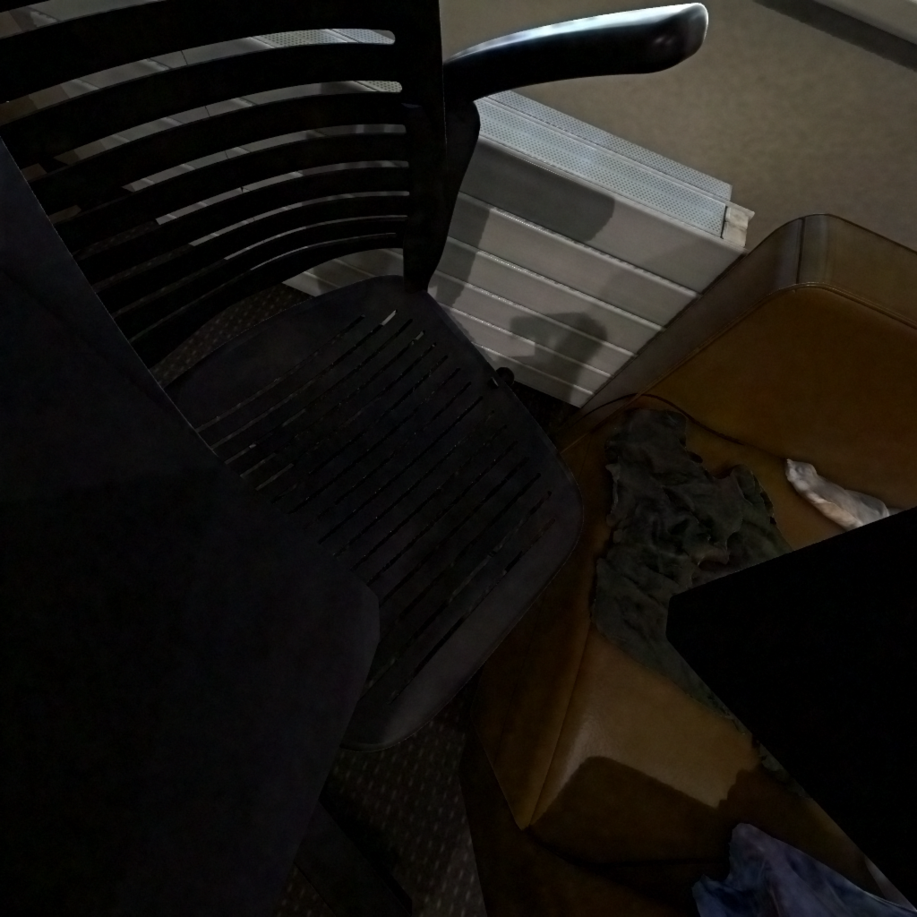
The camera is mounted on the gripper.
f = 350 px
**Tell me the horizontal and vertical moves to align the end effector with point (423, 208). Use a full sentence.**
To point right at point (423, 208), I need to shift 5.4 centimeters to the left and 25.1 centimeters up.

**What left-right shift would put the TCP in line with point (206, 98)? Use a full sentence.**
Compared with the fingertips, point (206, 98) sits off to the side by 20.2 centimeters to the left.

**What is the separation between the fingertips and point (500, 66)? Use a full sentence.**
The Euclidean distance from the gripper fingertips to point (500, 66) is 35.5 centimeters.

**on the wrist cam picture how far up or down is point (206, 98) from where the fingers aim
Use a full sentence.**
Seen from the wrist camera, point (206, 98) sits off the gripper axis vertically, at 27.1 centimeters up.

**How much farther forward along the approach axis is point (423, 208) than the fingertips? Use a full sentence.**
Counting only the direction the gripper points, point (423, 208) is ahead of the jaw tips by 33.0 centimeters.

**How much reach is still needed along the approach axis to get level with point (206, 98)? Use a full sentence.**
Point (206, 98) lies ahead of the gripper tips, along the gripper axis, by 21.8 centimeters.

